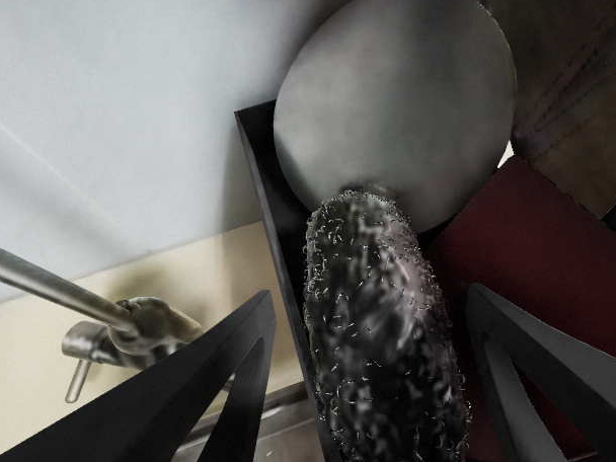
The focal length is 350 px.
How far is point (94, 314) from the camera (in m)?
0.144
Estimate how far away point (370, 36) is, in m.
0.160
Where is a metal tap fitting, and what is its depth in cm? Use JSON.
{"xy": [81, 333], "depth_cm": 18.0}
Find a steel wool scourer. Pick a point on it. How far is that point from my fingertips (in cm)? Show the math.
Where the fingertips would meet: at (369, 302), depth ≈ 11.4 cm
Steel wool scourer: at (417, 400), depth ≈ 10.2 cm
Ahead = object depth − fingertip depth = 10.2 − 11.4 = -1.2 cm
Right of the fingertips ≈ 1.4 cm
Down from the fingertips ≈ 2.7 cm
Straight-line distance = √(ahead² + right² + down²) = √((-1.2)² + 1.4² + 2.7²) = 3.3 cm
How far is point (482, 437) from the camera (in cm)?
11.8
